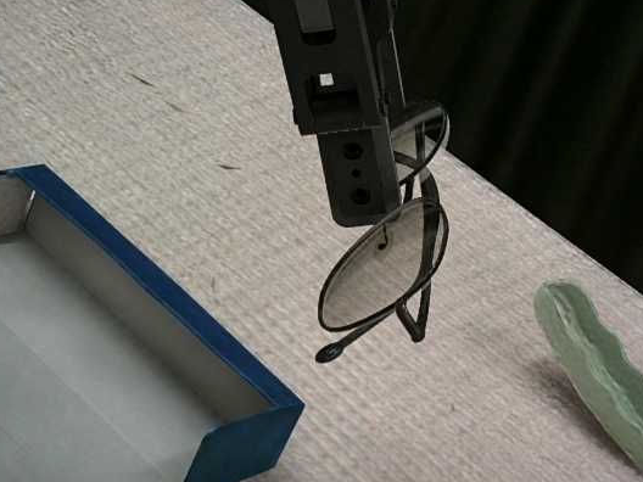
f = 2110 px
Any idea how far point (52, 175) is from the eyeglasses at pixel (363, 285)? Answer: about 273 millimetres
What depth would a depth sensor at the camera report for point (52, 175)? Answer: about 864 millimetres
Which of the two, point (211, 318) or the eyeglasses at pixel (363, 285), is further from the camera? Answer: point (211, 318)
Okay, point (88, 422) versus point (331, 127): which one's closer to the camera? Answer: point (331, 127)
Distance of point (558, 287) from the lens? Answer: about 916 millimetres
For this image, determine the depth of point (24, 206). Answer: about 873 millimetres
